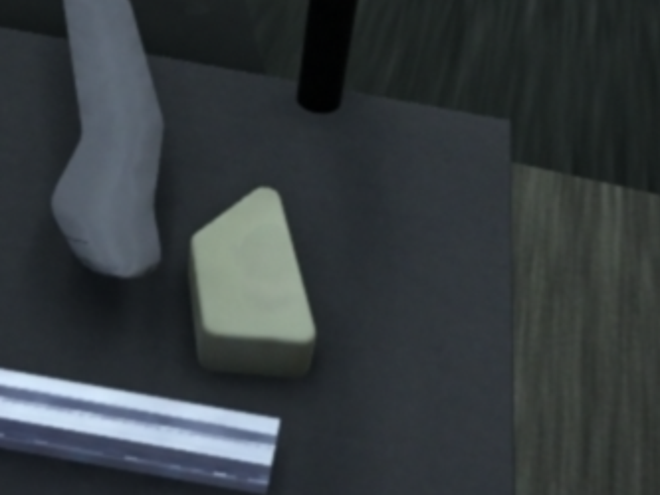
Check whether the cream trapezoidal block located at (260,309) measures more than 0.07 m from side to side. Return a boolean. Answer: False
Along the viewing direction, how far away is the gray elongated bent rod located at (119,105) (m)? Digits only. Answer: 0.56
